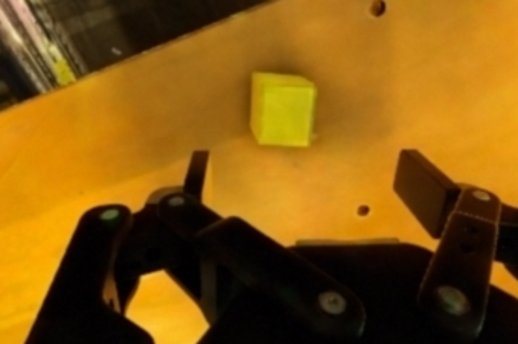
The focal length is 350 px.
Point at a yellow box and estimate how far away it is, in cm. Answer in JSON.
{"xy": [288, 98], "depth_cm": 17.9}
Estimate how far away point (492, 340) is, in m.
0.07
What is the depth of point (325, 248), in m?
0.09
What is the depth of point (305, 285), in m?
0.07
